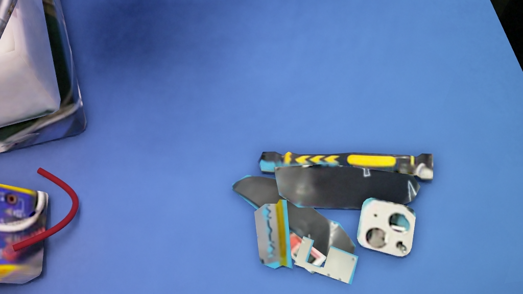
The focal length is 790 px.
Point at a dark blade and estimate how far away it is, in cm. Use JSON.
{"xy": [330, 182], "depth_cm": 53.6}
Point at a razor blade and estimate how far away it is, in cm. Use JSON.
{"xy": [271, 229], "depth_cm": 53.3}
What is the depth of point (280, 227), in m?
0.532
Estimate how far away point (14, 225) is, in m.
0.525
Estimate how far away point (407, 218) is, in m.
0.521
